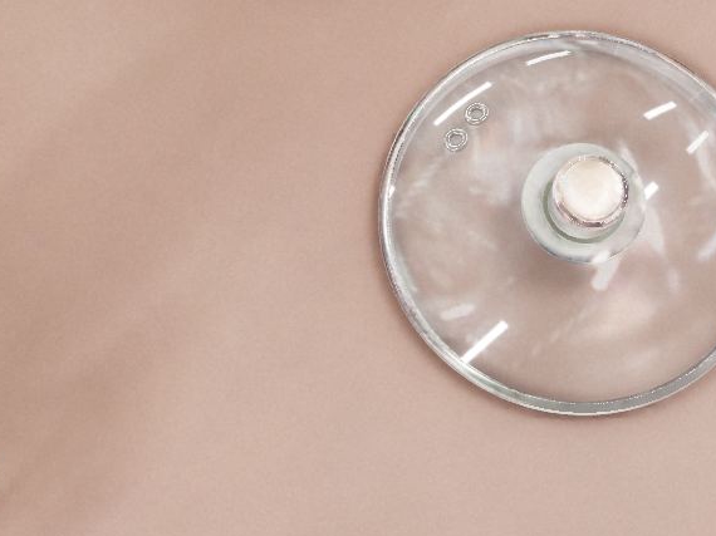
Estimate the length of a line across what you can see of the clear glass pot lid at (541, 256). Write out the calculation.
True size ≈ 23.9 cm
Endpoints: (440, 358), (712, 87)
Size in the image = √((712 - 440)² + (358 - 87)²) = 384 px
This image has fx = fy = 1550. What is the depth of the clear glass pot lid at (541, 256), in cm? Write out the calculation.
Distance = focal length · true size / size in the image = 1550 · 23.9 / 384 = 96.5 cm
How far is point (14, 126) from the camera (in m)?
0.977
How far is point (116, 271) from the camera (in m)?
0.952
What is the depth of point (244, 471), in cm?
91.9
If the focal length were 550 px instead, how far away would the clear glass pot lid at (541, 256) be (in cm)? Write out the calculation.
Distance = focal length · true size / size in the image = 550 · 23.9 / 384 = 34.2 cm
